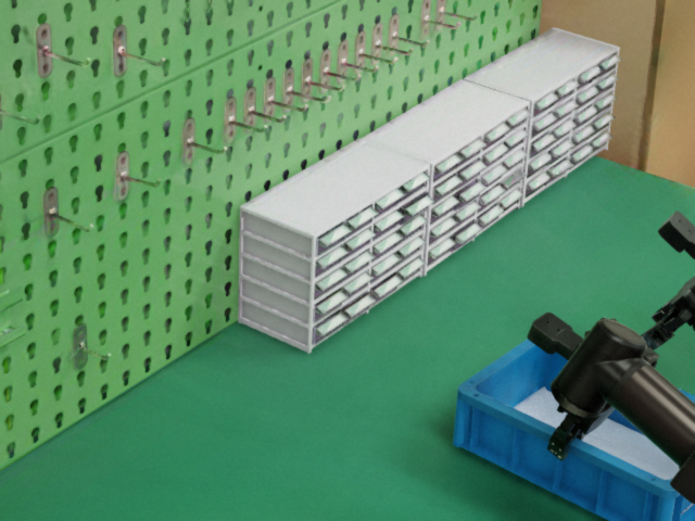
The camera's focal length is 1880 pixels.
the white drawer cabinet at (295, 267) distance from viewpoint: 10 feet
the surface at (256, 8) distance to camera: 10 feet
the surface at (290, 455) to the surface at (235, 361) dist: 1 foot
